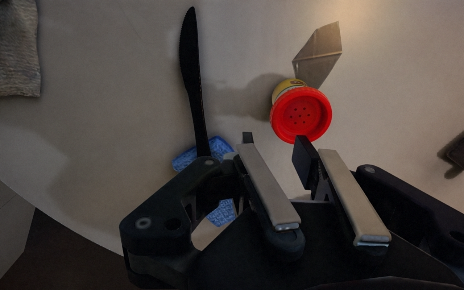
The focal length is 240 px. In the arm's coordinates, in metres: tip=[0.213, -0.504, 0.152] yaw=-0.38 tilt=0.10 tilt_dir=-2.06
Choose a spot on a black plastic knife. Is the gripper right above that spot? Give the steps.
Black plastic knife: at (193, 64)
Going straight down, the gripper lands at: (260, 101)
Error right in the picture ≈ -0.069 m
Error up in the picture ≈ 0.036 m
Picture right, in the arm's axes = (cos(yaw), sin(yaw)) = (cos(-0.38), sin(-0.38)) = (0.929, -0.371)
Picture up, in the arm's axes = (-sin(yaw), cos(yaw)) = (0.371, 0.929)
Move = error right * picture right + error up * picture up = -0.069 * (0.929, -0.371) + 0.036 * (0.371, 0.929) = (-0.051, 0.059) m
Target = tip + move = (0.213, -0.504) + (-0.051, 0.059) = (0.162, -0.445) m
Length of the move = sqrt((-0.051)^2 + 0.059^2) = 0.078 m
Lined up (within 0.02 m)? 0.078 >= 0.02, so no
